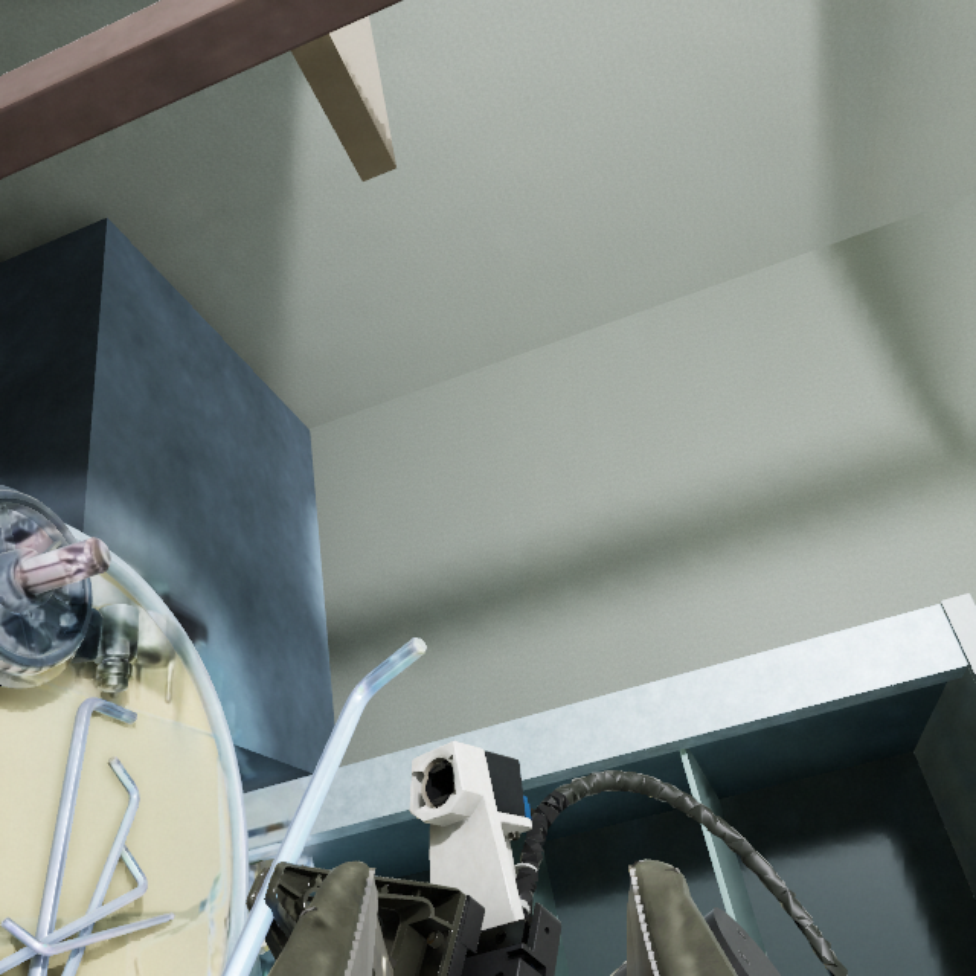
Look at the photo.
[request] Approach-axis distance from fingertips to the point at (x=534, y=871), please.
[reply] 19.8 centimeters
[request] How far is the hex key @ (x=292, y=842) laterally from where the fingertips are?
[reply] 7.6 centimeters to the left
[request] How far are the pincers' tips from the point at (x=545, y=801)?
[reply] 35.2 centimeters
